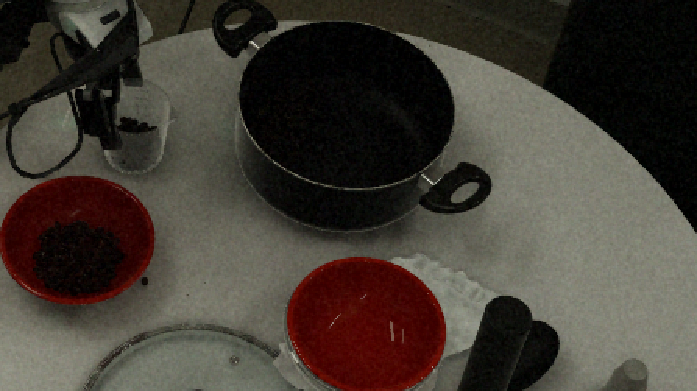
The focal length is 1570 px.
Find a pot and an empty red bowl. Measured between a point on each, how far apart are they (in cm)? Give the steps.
Pot: pixel (387, 80), depth: about 186.9 cm
Empty red bowl: pixel (345, 332), depth: about 165.1 cm
Gap in the image plane: about 27.3 cm
Depth gap = 186.9 - 165.1 = 21.8 cm
Straight-line distance = sqrt(gap in the image plane^2 + depth gap^2) = sqrt(27.3^2 + 21.8^2) = 34.9 cm
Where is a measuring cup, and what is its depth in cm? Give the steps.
Pixel: (139, 147)
Edges: (133, 174), (154, 82)
Size in the image = sqrt((154 - 133)^2 + (174 - 82)^2) = 94 px
Real size: about 10.7 cm
Distance = focal length * real size / size in the image = 1570 * 10.7 / 94 = 178.7 cm
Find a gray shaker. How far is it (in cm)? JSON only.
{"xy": [627, 388], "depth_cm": 158.8}
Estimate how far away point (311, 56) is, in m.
1.859
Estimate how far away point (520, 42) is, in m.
2.926
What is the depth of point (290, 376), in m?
1.606
